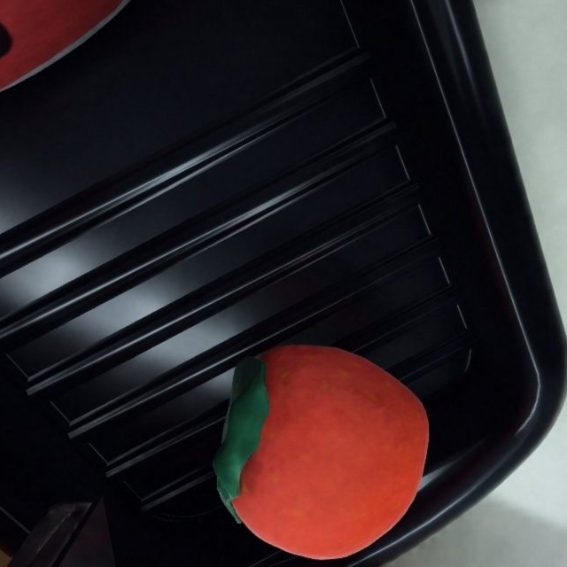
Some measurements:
Operator: Measured side to side, is the small red fruit larger than 100 mm?
Robot: No.
